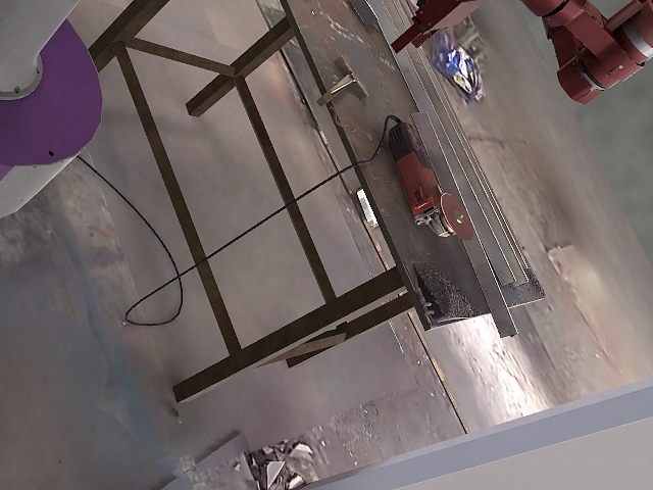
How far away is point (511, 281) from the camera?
1.610 m

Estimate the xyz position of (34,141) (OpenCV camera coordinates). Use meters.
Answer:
(-0.588, -0.208, 1.403)

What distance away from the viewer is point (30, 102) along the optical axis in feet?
4.726

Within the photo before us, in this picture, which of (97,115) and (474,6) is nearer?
(474,6)

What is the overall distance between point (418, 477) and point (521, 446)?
14.1 cm

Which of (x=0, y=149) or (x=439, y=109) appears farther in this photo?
(x=439, y=109)

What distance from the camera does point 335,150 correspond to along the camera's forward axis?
2982mm

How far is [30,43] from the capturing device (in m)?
1.329

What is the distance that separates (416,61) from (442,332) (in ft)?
4.821

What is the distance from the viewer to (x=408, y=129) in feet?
4.752

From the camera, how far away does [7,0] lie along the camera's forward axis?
48.90 inches

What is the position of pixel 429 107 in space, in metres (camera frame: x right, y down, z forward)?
(0.253, -0.338, 1.720)

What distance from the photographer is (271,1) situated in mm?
3172

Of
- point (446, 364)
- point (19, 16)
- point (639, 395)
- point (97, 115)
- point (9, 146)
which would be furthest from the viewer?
point (446, 364)

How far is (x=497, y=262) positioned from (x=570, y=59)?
2.144 feet

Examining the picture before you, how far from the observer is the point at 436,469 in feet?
2.451

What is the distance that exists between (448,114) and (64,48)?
36.49 inches
